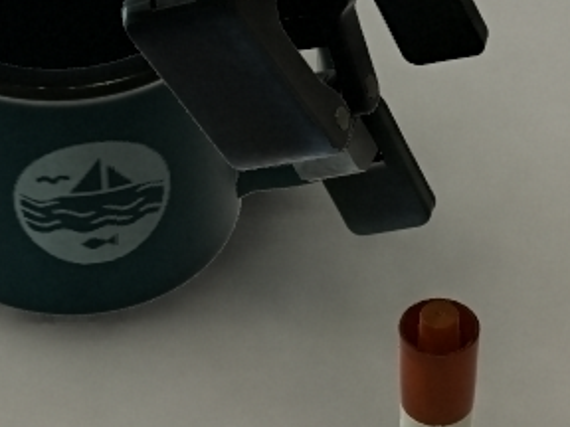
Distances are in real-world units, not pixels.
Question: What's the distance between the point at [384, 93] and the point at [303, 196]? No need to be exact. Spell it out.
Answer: five centimetres

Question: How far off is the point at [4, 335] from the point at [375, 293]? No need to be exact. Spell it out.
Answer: eleven centimetres

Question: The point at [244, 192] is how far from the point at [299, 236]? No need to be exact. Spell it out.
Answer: two centimetres

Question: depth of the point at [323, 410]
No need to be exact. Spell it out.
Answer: one hundred nine centimetres

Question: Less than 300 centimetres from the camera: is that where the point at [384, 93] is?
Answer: yes

